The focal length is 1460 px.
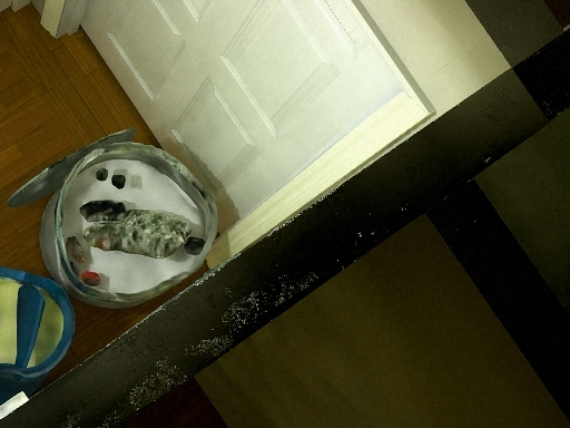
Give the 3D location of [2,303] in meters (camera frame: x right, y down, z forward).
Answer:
(-0.794, 0.252, 4.106)

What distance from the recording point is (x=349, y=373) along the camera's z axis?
3011 mm

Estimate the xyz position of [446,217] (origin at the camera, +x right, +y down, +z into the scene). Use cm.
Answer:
(24.1, 0.6, 216.8)

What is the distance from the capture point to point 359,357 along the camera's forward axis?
9.453 feet

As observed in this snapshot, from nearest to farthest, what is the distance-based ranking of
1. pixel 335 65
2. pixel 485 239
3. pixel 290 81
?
pixel 485 239 → pixel 335 65 → pixel 290 81

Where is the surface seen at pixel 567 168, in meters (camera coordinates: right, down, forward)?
(0.786, -0.126, 4.069)

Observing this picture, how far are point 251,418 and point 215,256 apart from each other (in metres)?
0.556

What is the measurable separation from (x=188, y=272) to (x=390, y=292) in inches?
64.17

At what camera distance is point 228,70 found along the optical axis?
143.05 inches

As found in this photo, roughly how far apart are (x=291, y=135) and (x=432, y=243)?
133.9 centimetres

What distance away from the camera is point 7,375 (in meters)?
4.020

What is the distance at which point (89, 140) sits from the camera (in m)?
4.551

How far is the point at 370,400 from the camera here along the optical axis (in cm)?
299.4

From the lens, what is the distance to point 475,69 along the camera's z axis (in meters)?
2.335

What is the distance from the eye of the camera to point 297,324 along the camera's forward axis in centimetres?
312.7

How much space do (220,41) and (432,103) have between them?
1.121m

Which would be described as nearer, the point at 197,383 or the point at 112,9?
the point at 112,9

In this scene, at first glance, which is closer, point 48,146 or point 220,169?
point 220,169

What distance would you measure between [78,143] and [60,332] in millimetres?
698

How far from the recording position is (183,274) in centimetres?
406.1

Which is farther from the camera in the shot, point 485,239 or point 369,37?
point 369,37

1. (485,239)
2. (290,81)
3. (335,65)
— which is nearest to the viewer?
(485,239)

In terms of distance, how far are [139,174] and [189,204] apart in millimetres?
172
